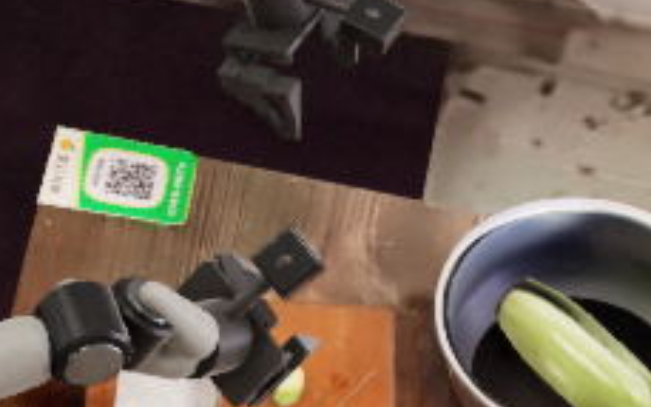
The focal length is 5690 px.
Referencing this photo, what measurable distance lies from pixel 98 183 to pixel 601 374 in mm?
468

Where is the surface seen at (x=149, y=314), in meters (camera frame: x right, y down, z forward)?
(-0.133, 0.084, 4.311)

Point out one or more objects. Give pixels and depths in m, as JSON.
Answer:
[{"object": "green qr code card", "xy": [115, 189], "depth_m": 4.801}]

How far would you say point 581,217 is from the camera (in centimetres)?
475.0

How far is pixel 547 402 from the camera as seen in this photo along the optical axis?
4.710 m

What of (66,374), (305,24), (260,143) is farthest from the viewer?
(260,143)

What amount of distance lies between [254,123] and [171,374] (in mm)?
1487

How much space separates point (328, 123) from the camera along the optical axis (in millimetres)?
5845

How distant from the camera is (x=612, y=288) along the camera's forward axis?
4786 mm

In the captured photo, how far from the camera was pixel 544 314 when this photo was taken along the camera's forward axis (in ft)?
15.383

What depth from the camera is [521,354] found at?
470.8 centimetres

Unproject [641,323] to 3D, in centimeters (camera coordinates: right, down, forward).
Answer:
(26.5, 10.0, 477.6)

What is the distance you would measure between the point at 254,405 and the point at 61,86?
1.444 m

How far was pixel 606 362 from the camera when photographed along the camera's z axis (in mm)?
4662

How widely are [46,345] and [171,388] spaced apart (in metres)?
0.389

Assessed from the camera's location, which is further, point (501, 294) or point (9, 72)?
point (9, 72)

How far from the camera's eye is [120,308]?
430.7 cm

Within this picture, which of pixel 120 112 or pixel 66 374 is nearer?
pixel 66 374
